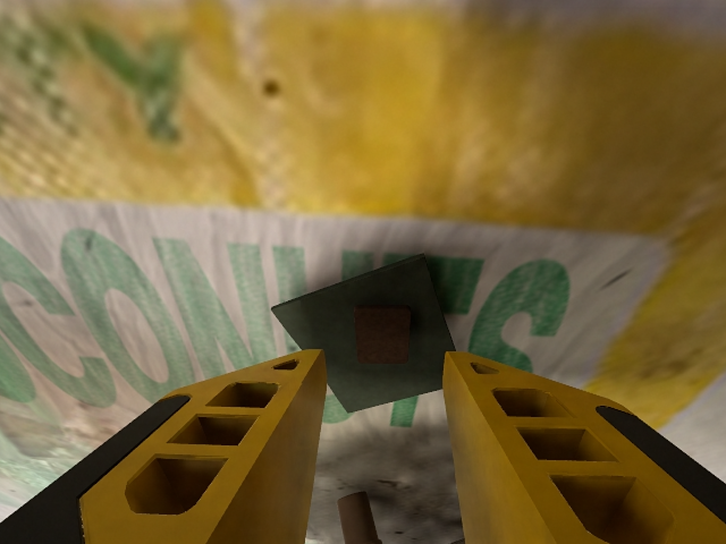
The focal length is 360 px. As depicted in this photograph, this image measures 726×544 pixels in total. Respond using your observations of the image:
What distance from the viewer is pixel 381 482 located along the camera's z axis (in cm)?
17.6

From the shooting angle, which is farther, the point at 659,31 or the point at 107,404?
the point at 107,404

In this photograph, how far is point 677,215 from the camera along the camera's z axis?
84 mm

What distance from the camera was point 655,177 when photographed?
3.08 inches

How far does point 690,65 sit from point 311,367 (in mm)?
94

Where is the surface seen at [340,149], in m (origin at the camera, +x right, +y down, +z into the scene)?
(-0.005, -0.026, 0.077)

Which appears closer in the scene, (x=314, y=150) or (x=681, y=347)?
(x=314, y=150)

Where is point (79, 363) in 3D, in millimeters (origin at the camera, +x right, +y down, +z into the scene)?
(-101, 33, 126)

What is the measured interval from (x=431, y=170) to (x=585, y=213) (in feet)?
0.13

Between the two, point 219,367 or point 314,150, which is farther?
point 219,367

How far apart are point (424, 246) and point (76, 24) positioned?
8.3 centimetres

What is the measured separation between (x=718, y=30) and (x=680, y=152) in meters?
0.02

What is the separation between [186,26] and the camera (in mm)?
64

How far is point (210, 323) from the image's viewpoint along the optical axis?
0.365 feet

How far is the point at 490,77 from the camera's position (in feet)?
0.22

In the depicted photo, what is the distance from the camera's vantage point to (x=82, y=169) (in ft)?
0.27

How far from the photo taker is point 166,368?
0.13m
